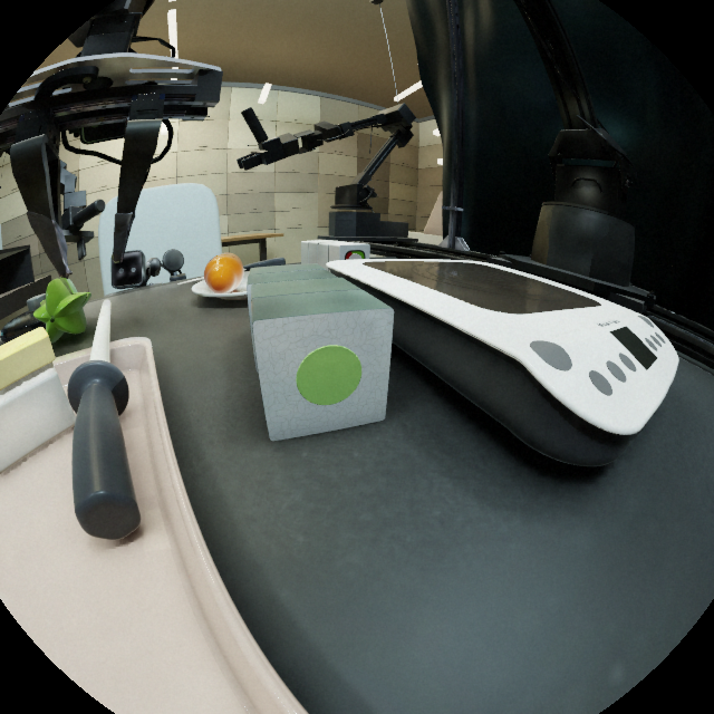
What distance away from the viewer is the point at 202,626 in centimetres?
3.1

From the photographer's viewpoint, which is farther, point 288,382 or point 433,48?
point 433,48

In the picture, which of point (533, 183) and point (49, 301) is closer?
point (49, 301)

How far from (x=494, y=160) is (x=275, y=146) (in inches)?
17.01

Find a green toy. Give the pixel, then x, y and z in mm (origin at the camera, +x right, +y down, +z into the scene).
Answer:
(60, 316), at (-204, -28, 130)

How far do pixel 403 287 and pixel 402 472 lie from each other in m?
0.07

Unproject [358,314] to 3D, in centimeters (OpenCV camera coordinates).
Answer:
(0.0, -1.1, 7.4)

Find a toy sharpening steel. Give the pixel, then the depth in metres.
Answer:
(108, 460), 0.045 metres

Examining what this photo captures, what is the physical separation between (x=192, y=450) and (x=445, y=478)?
0.07 metres

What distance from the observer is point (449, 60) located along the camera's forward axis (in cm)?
42.8

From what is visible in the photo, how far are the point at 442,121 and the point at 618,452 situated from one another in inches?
33.27

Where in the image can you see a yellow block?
(31, 355)

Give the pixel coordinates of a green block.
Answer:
(256, 291)

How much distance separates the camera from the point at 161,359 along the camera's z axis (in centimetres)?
12.7

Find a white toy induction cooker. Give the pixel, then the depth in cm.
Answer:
(515,345), 6.5 cm

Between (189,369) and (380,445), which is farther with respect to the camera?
(189,369)

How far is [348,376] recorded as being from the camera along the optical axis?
8.1 centimetres

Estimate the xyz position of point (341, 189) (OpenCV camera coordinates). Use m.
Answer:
(-0.035, -0.395, 0.622)

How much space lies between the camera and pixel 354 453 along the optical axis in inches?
3.13

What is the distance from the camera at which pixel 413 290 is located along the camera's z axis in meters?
0.11

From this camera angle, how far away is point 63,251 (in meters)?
0.09

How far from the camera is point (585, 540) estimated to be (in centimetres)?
4.7
